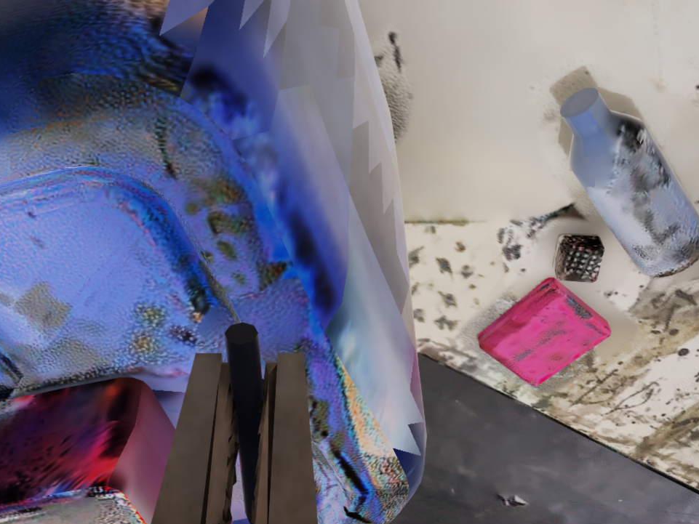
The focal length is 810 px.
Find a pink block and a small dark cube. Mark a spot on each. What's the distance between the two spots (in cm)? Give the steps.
Pink block: at (544, 349), depth ≈ 74.6 cm
Small dark cube: at (582, 254), depth ≈ 66.7 cm
Offset across the image ≈ 8.0 cm
Depth offset = 74.6 − 66.7 = 7.9 cm
Total distance = √(offset across the image² + depth offset²) = √(8.0² + 7.9²) = 11.2 cm
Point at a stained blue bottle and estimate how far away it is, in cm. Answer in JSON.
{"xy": [629, 205], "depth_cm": 58.6}
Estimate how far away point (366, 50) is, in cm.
46.6
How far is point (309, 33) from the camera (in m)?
0.306
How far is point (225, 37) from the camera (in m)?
0.227
